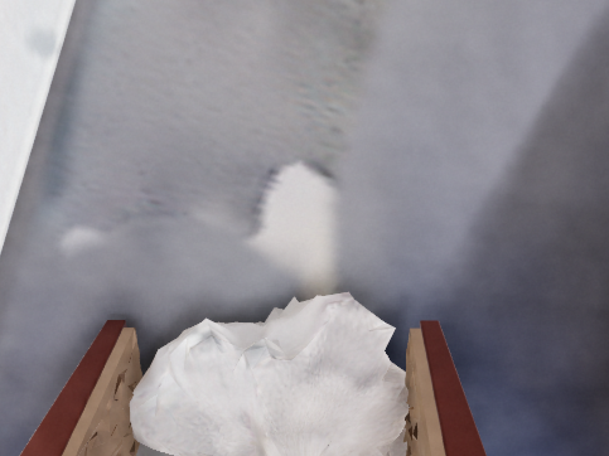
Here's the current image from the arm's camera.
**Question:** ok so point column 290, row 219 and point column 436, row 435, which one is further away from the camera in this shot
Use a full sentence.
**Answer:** Between point column 290, row 219 and point column 436, row 435, the object deeper in the scene is point column 290, row 219.

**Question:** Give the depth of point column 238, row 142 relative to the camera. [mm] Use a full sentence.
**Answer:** The photo places point column 238, row 142 at a depth of 131 millimetres.

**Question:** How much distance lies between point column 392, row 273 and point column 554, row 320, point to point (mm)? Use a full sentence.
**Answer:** The distance of point column 392, row 273 from point column 554, row 320 is about 42 millimetres.

